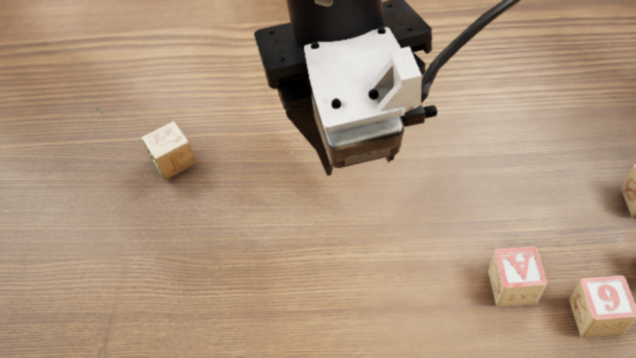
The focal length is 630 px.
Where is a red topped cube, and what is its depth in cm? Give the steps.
Location: (590, 311)
Edges: (600, 277), (605, 336)
Span in pixels = sqrt((605 - 600)^2 + (336 - 277)^2) = 59 px
Actual span ≈ 4.0 cm
Distance = focal length * actual span / span in pixels = 630 * 4.0 / 59 = 42.7 cm
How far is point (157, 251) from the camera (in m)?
0.491
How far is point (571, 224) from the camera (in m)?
0.479
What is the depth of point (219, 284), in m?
0.470
